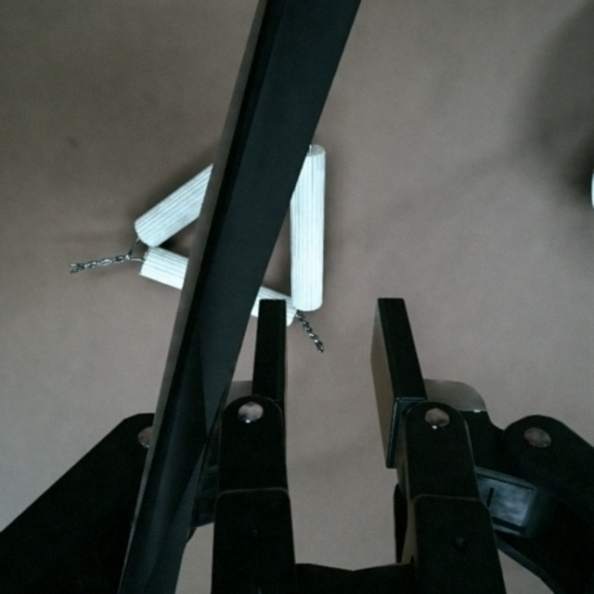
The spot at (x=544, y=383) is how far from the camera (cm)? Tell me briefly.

The distance between the lens and the spot at (x=544, y=383) is 24.3cm.

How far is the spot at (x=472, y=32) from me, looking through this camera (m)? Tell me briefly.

The depth of the spot at (x=472, y=32) is 0.171m.

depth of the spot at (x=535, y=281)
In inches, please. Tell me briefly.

In this image, the depth of the spot at (x=535, y=281) is roughly 8.5in.

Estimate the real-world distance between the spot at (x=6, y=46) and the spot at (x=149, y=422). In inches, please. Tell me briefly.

The real-world distance between the spot at (x=6, y=46) and the spot at (x=149, y=422) is approximately 4.9in.

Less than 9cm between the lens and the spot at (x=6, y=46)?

Nope.

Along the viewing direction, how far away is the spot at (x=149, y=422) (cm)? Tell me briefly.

The distance between the lens and the spot at (x=149, y=422) is 11.5cm.

